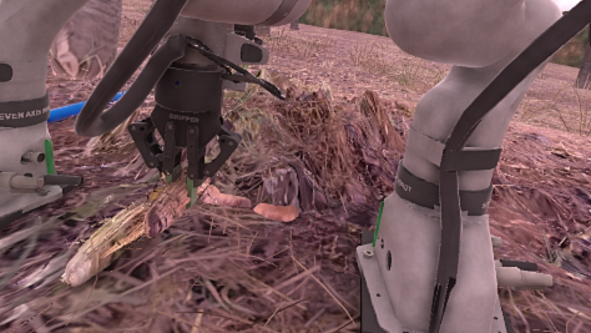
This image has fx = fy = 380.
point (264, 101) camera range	96cm.
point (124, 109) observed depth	38cm.
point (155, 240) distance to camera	54cm.
